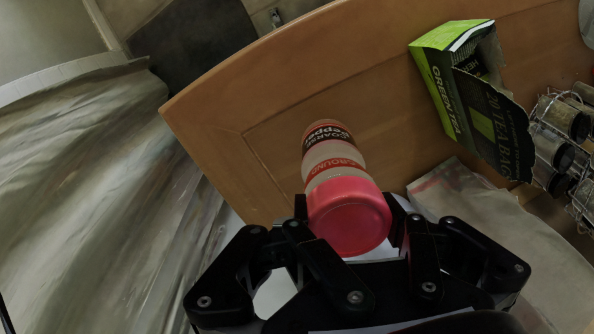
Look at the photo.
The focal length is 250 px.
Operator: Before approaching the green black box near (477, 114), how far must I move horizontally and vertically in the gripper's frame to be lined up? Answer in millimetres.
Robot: right 127 mm / up 66 mm
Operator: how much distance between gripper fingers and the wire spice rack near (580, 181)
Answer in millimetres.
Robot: 320 mm
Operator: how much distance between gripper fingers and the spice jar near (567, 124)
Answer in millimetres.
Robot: 342 mm
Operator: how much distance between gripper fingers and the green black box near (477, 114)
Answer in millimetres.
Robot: 147 mm
